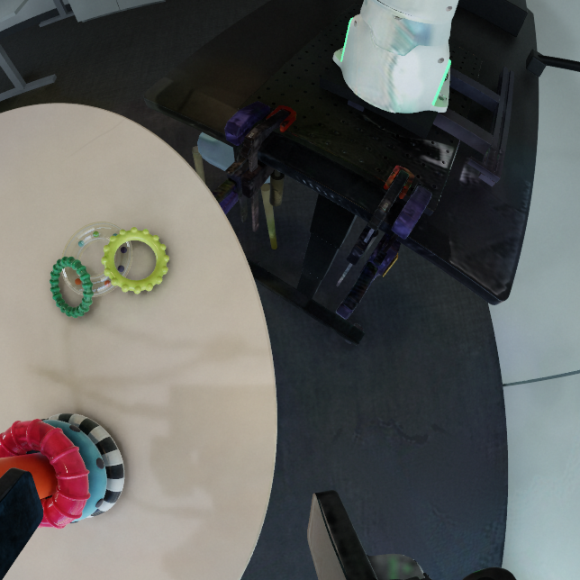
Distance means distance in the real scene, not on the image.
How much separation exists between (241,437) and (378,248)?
0.961 feet

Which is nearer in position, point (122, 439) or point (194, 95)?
point (122, 439)

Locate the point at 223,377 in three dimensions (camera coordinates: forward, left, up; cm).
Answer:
(29.8, 5.7, -8.0)

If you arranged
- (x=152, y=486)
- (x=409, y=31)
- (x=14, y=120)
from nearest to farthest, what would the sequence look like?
1. (x=152, y=486)
2. (x=409, y=31)
3. (x=14, y=120)

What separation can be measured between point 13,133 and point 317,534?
0.62 meters

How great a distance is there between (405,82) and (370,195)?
15.8 cm

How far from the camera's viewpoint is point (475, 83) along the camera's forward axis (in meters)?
0.47

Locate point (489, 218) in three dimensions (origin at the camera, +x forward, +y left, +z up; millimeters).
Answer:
(427, -287, 91)

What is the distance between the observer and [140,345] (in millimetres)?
301

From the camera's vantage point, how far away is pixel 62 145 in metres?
0.37

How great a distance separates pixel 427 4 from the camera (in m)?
0.26

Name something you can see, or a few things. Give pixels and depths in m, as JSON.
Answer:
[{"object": "red ring", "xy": [47, 443], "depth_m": 0.194}, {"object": "dark green ring", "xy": [88, 297], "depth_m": 0.287}]

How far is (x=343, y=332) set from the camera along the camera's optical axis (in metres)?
1.24

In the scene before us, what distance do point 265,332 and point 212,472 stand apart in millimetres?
137

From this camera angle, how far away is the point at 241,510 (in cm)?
26.4

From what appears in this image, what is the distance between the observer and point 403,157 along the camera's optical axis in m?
0.43

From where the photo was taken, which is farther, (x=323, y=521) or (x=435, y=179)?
(x=435, y=179)

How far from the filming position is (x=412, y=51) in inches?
12.87
